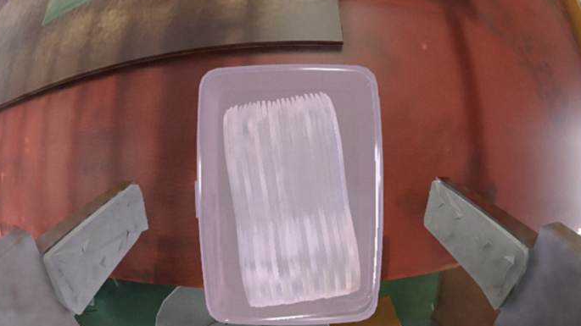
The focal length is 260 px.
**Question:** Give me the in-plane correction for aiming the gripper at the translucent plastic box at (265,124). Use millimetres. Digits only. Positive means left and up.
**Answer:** +6, +21

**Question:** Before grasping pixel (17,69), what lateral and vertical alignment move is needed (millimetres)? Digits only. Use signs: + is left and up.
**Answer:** +185, +69

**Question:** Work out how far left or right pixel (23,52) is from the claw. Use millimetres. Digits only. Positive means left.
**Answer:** +182

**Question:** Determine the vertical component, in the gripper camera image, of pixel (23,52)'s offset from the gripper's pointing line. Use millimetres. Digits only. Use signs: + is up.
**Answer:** +80

